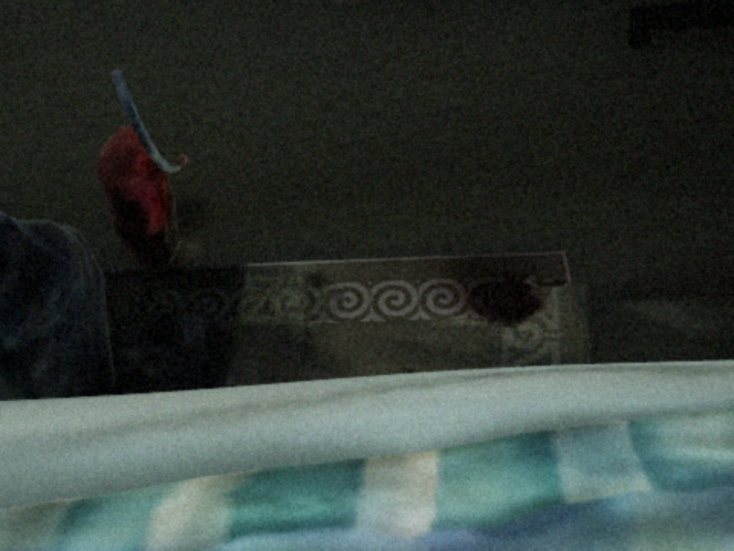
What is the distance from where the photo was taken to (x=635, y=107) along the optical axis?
190.6cm

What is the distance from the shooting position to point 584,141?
6.101 feet

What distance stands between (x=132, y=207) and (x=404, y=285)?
56.2 cm

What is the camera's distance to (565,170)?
1.814 m

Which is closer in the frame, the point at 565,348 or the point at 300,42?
the point at 565,348

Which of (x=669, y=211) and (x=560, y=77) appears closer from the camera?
(x=669, y=211)

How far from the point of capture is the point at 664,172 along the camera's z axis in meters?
1.779

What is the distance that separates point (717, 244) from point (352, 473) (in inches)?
60.97

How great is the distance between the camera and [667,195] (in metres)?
1.740

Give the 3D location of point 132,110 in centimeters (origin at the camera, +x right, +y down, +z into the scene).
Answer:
(-38.8, -27.2, 133.8)

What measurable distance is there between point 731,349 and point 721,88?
71.3cm

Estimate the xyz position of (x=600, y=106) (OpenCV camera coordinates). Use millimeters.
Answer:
(542, -393, 1922)

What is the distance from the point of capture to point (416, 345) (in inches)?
62.02

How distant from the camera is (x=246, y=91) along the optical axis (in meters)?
2.103

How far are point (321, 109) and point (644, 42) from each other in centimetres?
79.9

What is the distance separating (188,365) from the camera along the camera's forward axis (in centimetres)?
160.5

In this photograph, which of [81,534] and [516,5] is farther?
[516,5]
